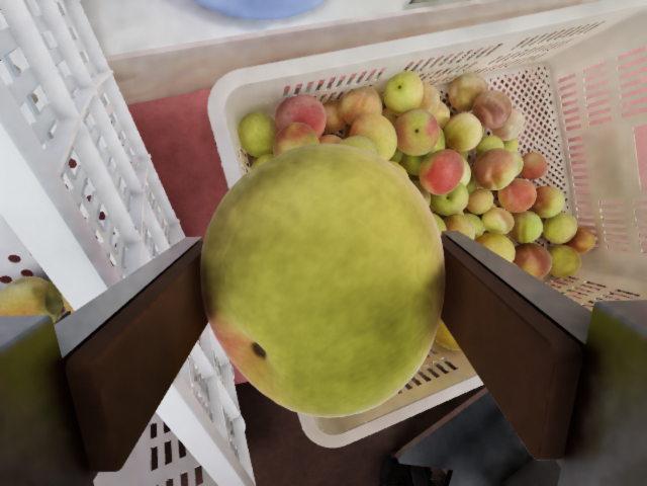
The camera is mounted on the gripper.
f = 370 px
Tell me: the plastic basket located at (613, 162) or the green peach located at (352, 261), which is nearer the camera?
The green peach
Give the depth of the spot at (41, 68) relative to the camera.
18.1 centimeters
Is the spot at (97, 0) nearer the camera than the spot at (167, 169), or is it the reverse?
The spot at (97, 0)
